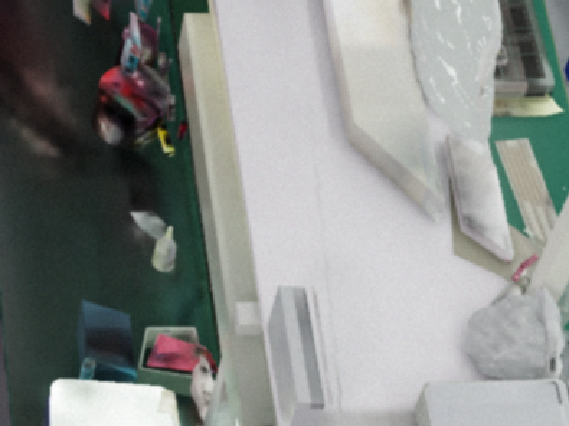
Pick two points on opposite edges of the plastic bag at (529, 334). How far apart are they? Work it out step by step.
Real size ~ 15.1 cm
Edge pixels: (466, 334), (565, 335)
Size in pixels = sqrt((565 - 466)**2 + (335 - 334)**2) = 99 px
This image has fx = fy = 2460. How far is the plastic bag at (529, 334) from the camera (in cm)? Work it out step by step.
Depth = focal length * real size / size in pixels = 2460 * 15.1 / 99 = 375.2 cm
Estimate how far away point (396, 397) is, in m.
3.684
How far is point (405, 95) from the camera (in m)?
3.938
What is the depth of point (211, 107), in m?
3.955
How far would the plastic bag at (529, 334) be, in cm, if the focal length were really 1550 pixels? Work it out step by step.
Depth = focal length * real size / size in pixels = 1550 * 15.1 / 99 = 236.4 cm
